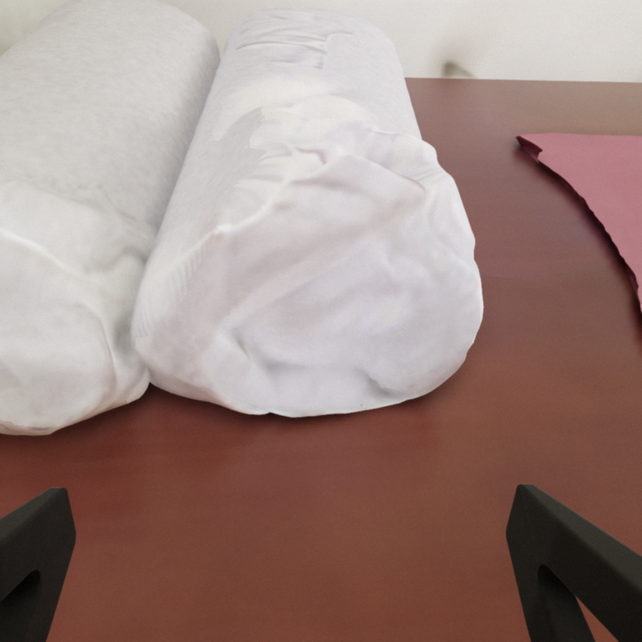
Lining my fingers up with the rolled white towel @ (x=271, y=220) takes a sideways move of 0.3 inches left.
Between the spot at pixel (x=185, y=83) and the spot at pixel (x=245, y=552), the closer to the fingers is the spot at pixel (x=245, y=552).
Getting the TCP in line with the spot at pixel (x=323, y=558) takes 0.3 inches right and 2.9 inches down.
Seen from the camera, the rolled white towel @ (x=271, y=220) lies at a depth of 6.4 inches.
